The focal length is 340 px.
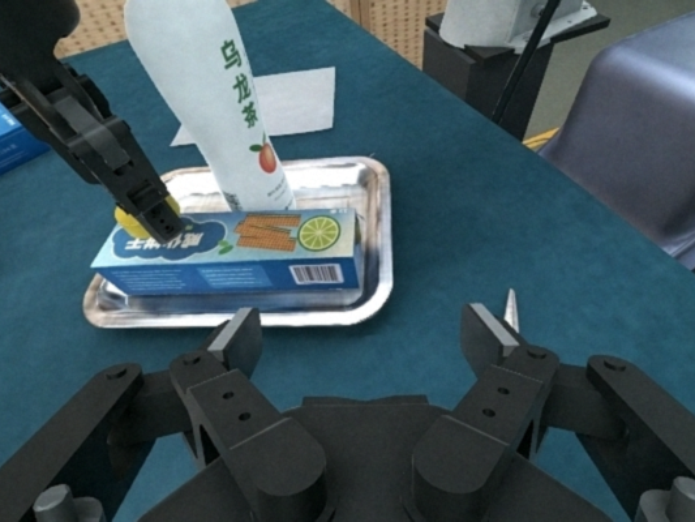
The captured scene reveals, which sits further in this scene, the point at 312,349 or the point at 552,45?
the point at 552,45

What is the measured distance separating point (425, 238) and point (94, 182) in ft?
0.79

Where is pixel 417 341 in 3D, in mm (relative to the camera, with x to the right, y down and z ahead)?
(52, 59, 252)

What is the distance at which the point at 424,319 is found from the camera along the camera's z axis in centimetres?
26.2

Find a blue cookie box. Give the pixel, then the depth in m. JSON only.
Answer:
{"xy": [218, 243], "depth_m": 0.269}

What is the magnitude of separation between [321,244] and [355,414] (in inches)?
7.24

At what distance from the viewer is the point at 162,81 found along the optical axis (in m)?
0.21

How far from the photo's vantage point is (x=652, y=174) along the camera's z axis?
407 mm

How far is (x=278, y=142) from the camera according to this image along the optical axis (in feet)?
1.38

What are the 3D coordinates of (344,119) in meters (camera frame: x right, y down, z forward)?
(-0.003, -0.178, 0.433)

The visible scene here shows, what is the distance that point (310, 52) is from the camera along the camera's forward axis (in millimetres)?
557

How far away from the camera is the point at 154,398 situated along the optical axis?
9.5 centimetres

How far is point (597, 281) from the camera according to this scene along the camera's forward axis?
261 millimetres

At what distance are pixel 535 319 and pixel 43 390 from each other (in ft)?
1.24

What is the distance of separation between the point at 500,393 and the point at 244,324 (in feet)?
0.29

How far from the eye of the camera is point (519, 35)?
0.47 meters

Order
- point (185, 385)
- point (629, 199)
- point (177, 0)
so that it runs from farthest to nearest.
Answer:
point (629, 199), point (177, 0), point (185, 385)

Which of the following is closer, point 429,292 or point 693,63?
point 429,292
